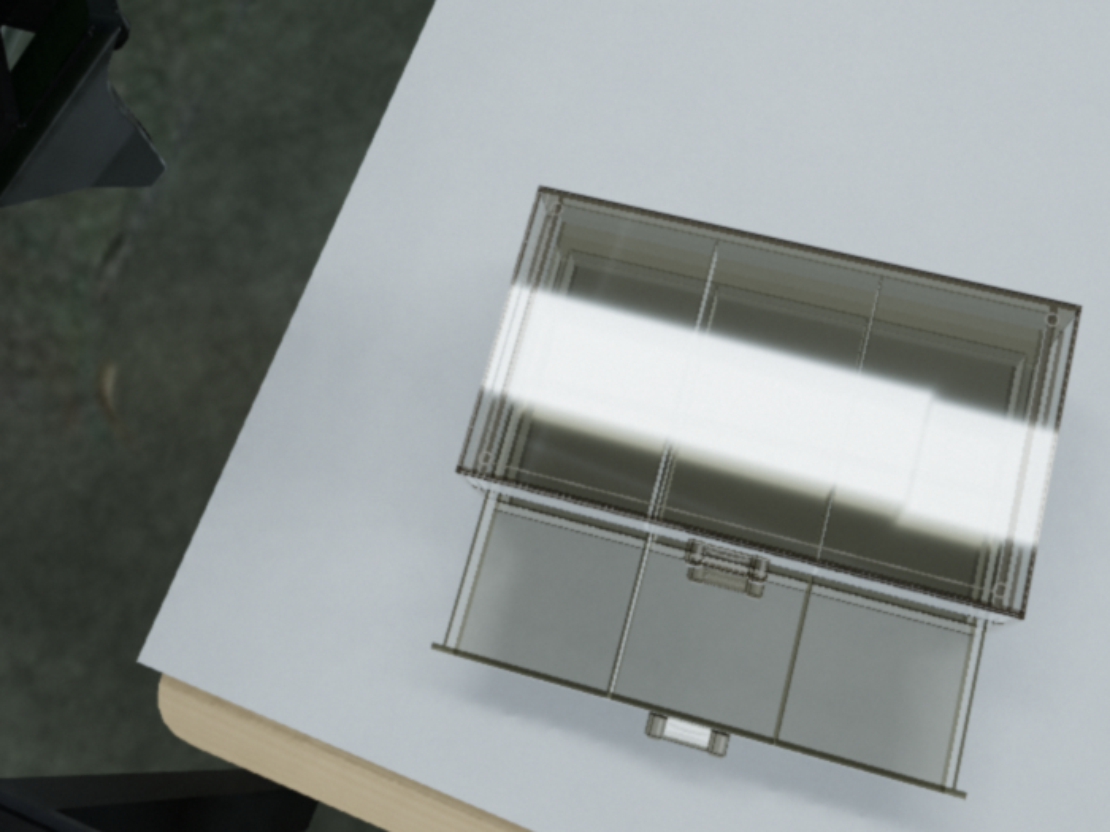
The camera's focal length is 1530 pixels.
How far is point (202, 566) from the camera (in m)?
0.75
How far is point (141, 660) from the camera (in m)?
0.74
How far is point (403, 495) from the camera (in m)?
0.75
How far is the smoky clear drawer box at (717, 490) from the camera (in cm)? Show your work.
Physical size ≈ 23.7 cm
Edge pixels: (466, 435), (1035, 561)
Size in pixels = √((1035 - 466)² + (561 - 435)²) = 583 px
Distance = focal length × physical size / size in pixels = 1530 × 23.7 / 583 = 62.2 cm
